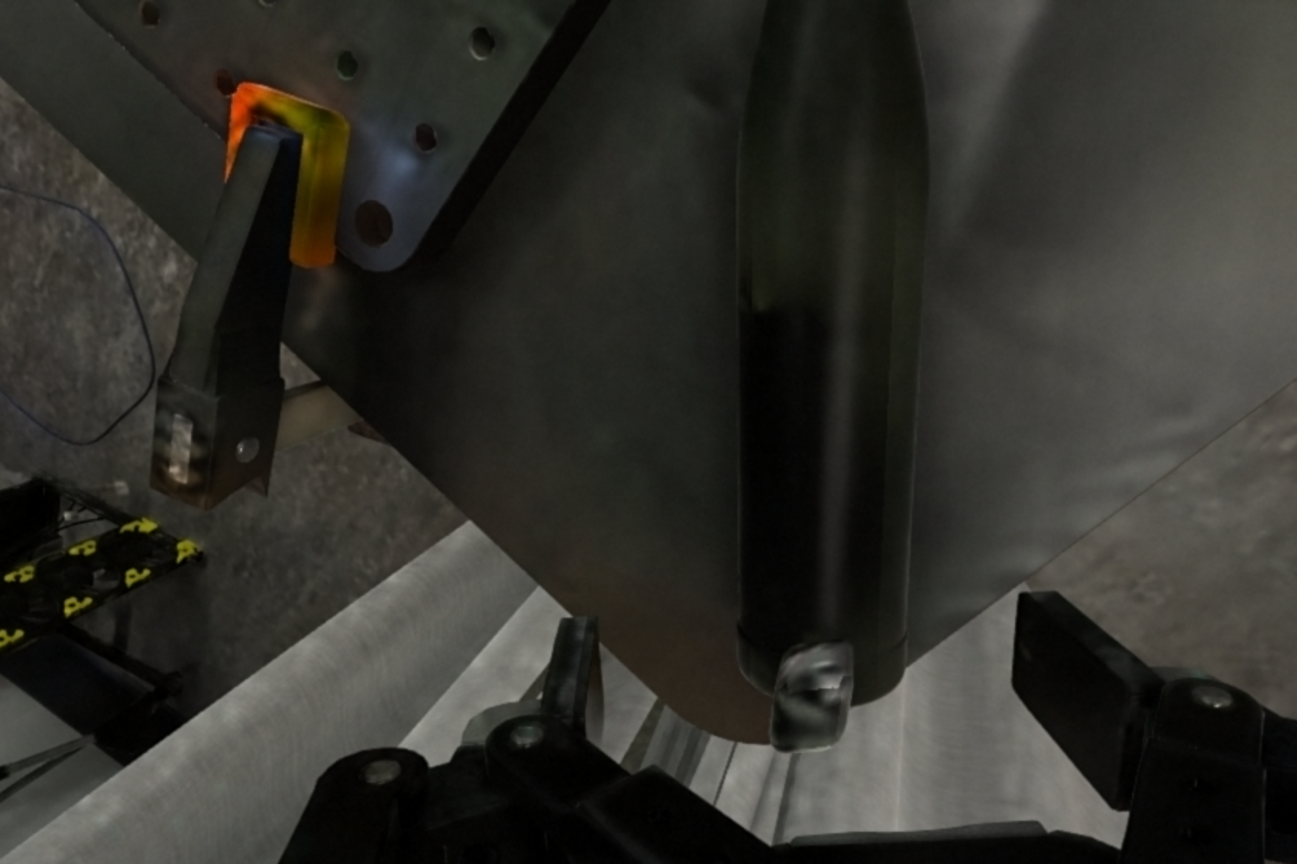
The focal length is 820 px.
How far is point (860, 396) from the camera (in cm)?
16.3
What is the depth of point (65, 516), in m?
1.54
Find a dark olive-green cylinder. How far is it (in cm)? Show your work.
Pixel: (858, 384)
Opposite edges: (738, 376), (919, 376)
Size in the image = 919 - 738 = 181 px
Real size ~ 3.7 cm
Distance = focal length * real size / size in the image = 820 * 3.7 / 181 = 16.8 cm
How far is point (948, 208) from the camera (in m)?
0.18
